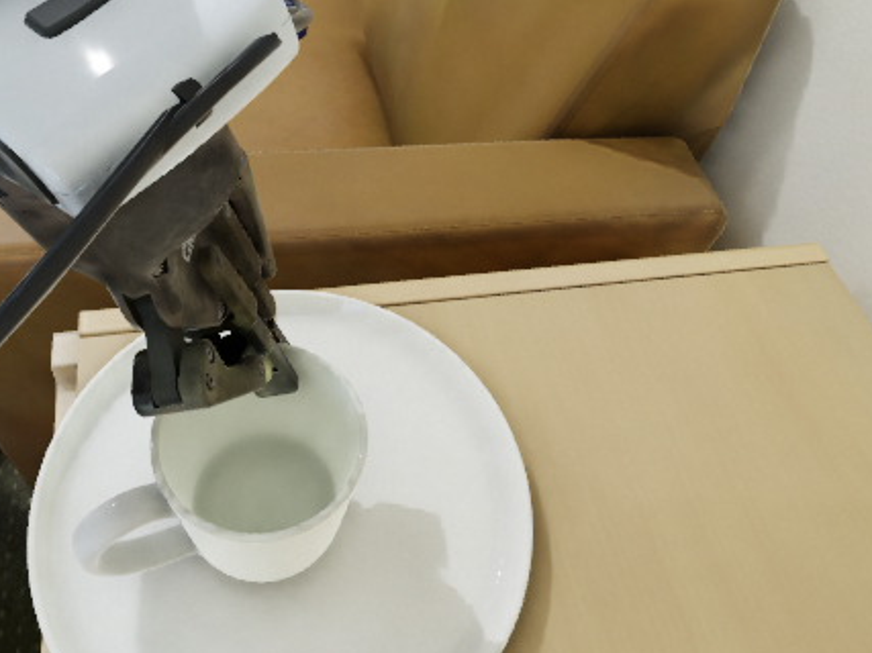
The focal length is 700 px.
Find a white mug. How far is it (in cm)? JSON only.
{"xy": [227, 462], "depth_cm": 38.0}
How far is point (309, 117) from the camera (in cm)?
101.4
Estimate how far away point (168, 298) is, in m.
0.23
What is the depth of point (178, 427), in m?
0.32
